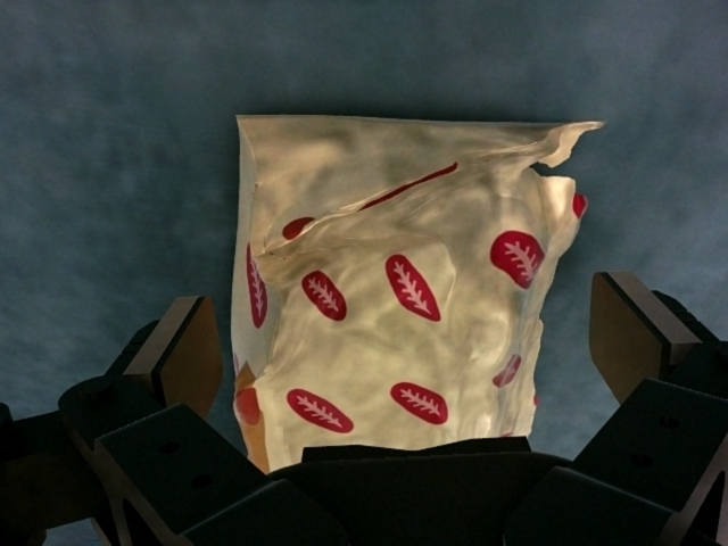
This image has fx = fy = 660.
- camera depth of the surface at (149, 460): 0.08 metres.
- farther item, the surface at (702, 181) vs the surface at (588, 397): The surface at (588, 397).
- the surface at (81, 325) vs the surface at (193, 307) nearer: The surface at (193, 307).
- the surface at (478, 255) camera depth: 0.14 metres.
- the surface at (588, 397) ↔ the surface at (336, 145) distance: 0.12 metres.
